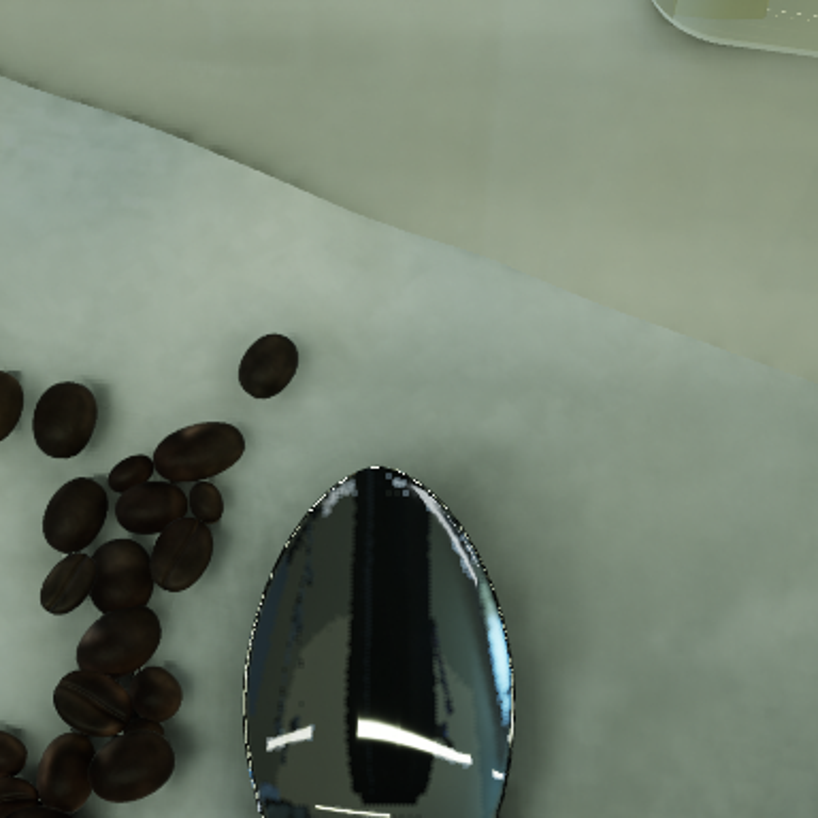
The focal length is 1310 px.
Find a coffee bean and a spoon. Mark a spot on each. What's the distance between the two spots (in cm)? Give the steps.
Coffee bean: pixel (269, 352), depth ≈ 18.9 cm
Spoon: pixel (335, 637), depth ≈ 17.0 cm
Difference across the image ≈ 3.9 cm
Depth difference = 18.9 - 17.0 = 1.9 cm
Total distance = √(difference across the image² + depth difference²) = √(3.9² + 1.9²) = 4.3 cm
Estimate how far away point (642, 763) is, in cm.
17.5
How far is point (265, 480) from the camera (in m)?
0.19
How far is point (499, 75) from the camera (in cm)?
21.6
